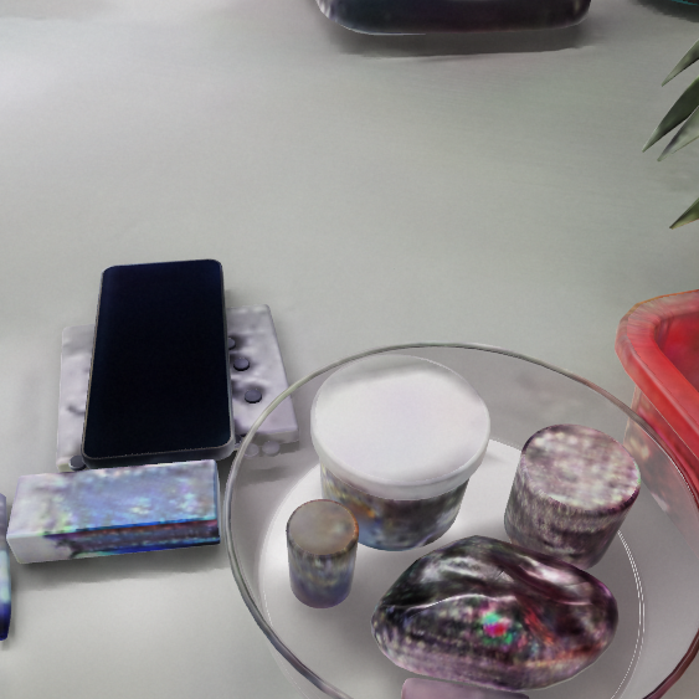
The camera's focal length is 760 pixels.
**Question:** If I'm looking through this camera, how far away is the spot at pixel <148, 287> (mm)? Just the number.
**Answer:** 464

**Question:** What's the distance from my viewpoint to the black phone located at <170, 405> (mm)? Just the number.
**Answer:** 391

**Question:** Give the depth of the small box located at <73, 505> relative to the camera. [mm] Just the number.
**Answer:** 340

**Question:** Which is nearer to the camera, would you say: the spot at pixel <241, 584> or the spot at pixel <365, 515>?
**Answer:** spot at pixel <241, 584>

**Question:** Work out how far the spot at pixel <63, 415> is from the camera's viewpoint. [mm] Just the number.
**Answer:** 396

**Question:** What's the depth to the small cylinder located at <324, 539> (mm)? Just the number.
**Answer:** 304

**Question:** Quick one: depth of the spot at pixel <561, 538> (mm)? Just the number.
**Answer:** 327

